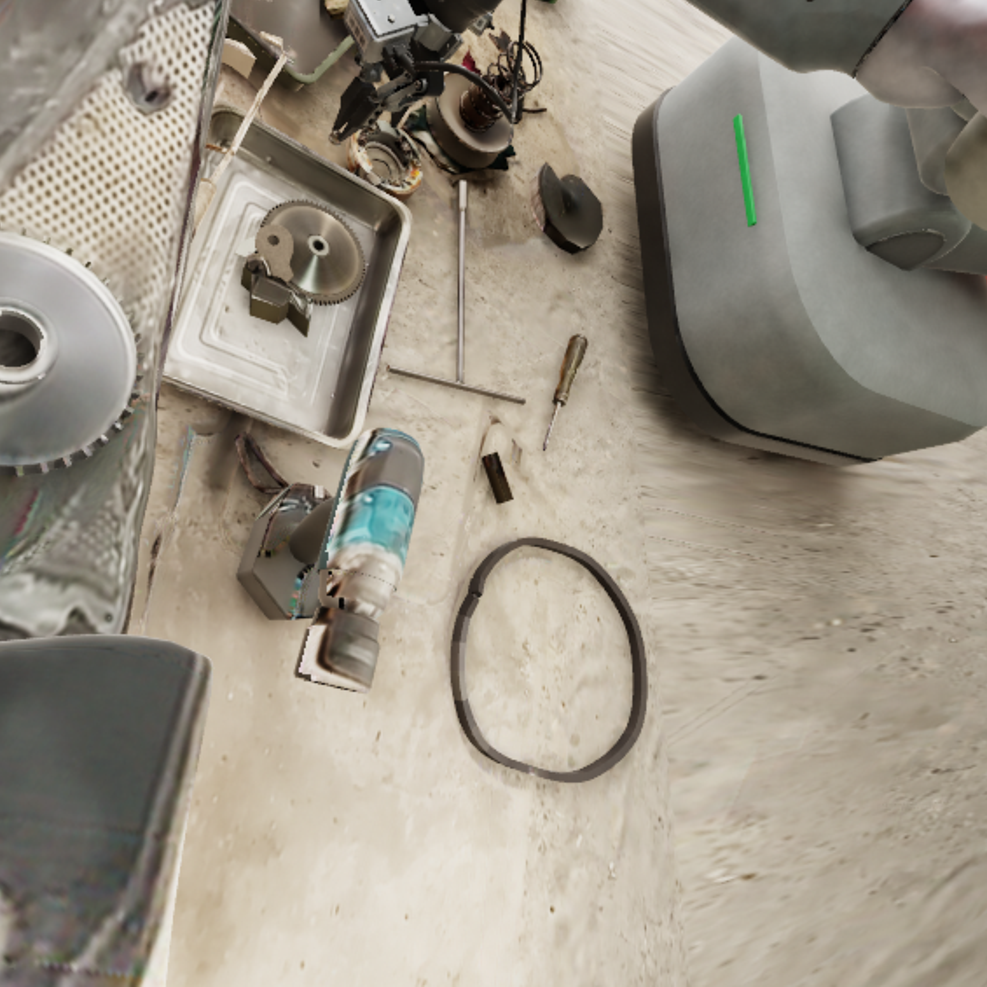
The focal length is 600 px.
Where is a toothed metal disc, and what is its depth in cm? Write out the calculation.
Position in the image: (317, 231)
Opposite edges: (290, 200), (345, 300)
Span in the image = √((345 − 290)² + (300 − 200)²) = 114 px
Physical span ≈ 12.5 cm
Depth = focal length × physical span ÷ span in the image = 600 × 12.5 ÷ 114 = 65.8 cm
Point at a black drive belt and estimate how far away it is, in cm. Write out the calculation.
Position in the image: (634, 727)
Opposite edges: (549, 539), (549, 779)
Span in the image = 779 − 539 = 240 px
Physical span ≈ 27.5 cm
Depth = focal length × physical span ÷ span in the image = 600 × 27.5 ÷ 240 = 68.8 cm
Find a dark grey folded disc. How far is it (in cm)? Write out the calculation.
Position in the image: (566, 227)
Opposite edges: (534, 173), (595, 242)
Span in the image = √((595 − 534)² + (242 − 173)²) = 92 px
Physical span ≈ 13.5 cm
Depth = focal length × physical span ÷ span in the image = 600 × 13.5 ÷ 92 = 88.0 cm
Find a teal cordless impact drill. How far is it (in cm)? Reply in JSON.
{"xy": [341, 580], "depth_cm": 38.2}
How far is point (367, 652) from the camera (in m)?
0.373
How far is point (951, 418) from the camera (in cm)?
84.5
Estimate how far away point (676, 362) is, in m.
0.831
